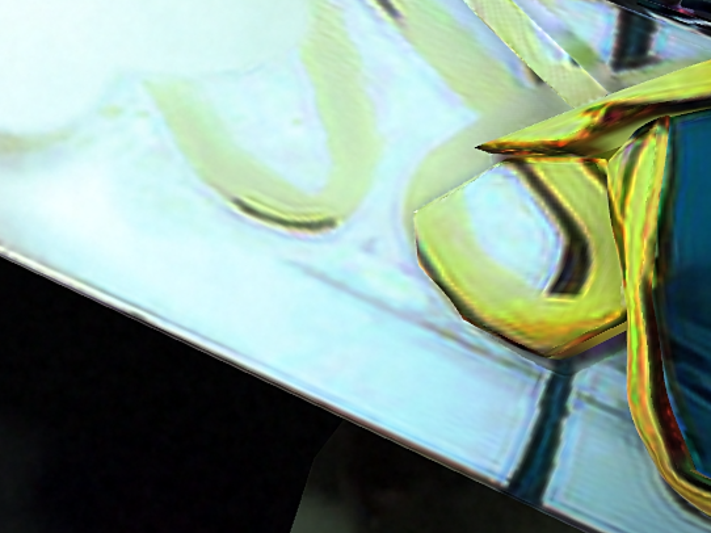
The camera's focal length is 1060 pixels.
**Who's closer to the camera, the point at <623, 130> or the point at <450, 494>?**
point at <623, 130>

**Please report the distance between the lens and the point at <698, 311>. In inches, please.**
8.9

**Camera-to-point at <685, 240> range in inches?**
8.9

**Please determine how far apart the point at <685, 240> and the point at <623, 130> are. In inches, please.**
1.1

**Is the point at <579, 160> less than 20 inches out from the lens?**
yes

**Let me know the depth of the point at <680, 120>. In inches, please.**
9.2

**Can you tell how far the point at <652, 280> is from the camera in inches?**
9.0

